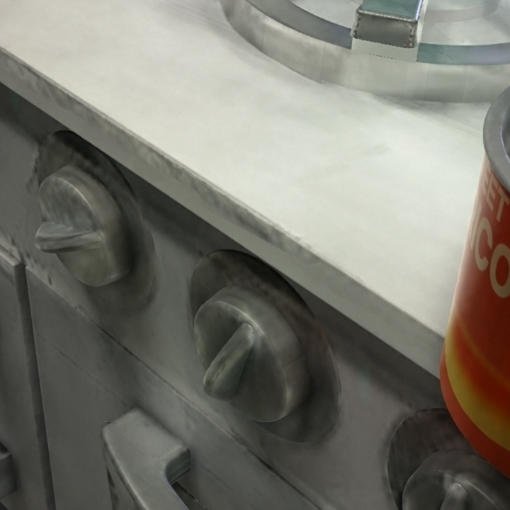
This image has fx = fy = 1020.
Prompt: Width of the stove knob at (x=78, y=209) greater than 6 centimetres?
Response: No

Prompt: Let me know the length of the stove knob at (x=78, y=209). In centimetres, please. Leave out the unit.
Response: 3.7

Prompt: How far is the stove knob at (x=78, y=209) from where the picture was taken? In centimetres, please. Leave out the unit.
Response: 30.1

